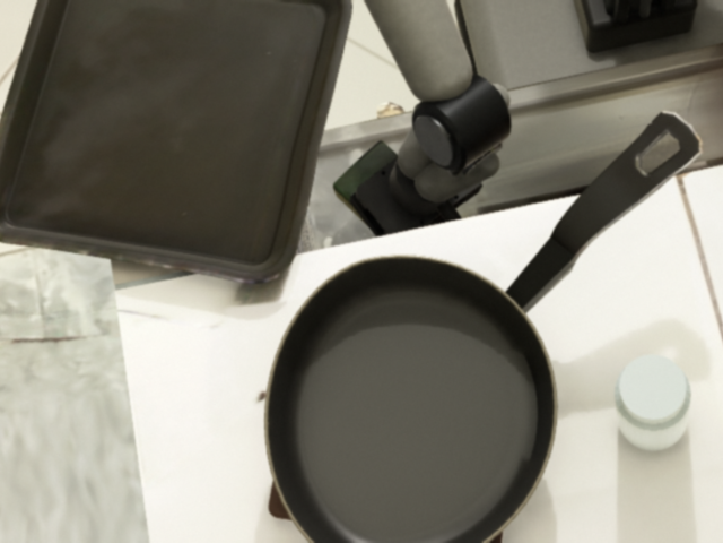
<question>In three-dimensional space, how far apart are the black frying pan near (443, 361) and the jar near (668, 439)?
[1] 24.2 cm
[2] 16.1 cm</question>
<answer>[2]</answer>
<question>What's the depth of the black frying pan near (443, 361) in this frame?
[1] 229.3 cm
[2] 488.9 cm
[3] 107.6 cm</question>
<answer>[3]</answer>
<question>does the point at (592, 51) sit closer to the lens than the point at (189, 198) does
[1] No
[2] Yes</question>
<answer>[1]</answer>
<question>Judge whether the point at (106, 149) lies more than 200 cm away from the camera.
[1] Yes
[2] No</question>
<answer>[2]</answer>
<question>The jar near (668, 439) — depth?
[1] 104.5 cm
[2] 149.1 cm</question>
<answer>[1]</answer>
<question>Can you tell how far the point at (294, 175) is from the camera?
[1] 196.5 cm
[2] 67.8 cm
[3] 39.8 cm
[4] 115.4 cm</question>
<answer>[4]</answer>
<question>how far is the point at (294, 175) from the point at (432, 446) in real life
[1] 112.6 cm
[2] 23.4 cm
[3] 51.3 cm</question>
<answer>[2]</answer>
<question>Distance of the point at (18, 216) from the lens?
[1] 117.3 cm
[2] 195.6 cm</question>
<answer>[1]</answer>
